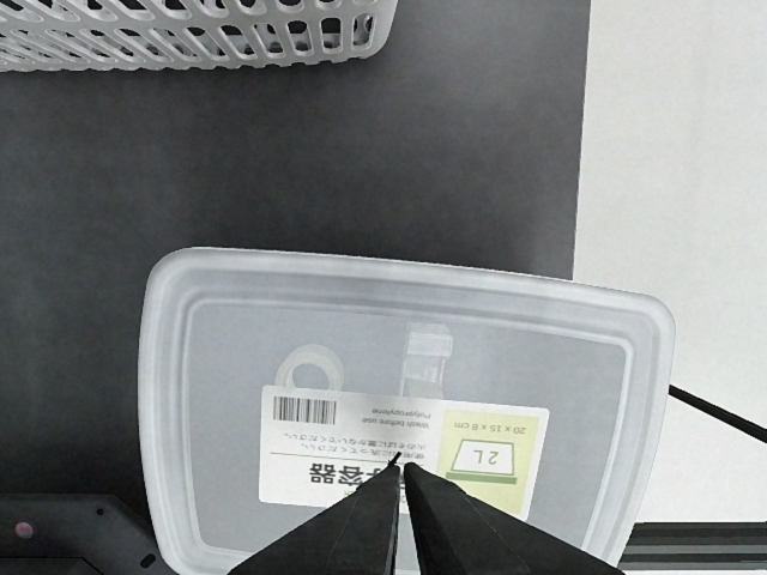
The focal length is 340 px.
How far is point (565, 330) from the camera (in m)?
0.128
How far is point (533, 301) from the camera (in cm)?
12.6
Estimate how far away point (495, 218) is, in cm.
21.5
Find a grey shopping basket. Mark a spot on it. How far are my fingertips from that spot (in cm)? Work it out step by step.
Where the fingertips would meet: pixel (402, 483), depth ≈ 12.1 cm
Grey shopping basket: pixel (313, 38), depth ≈ 16.0 cm
Forward = object depth − fingertip depth = 16.0 − 12.1 = 3.9 cm
Right of the fingertips ≈ -4.0 cm
Down from the fingertips ≈ -18.9 cm
Straight-line distance = √(forward² + right² + down²) = √(3.9² + (-4.0)² + (-18.9)²) = 19.7 cm
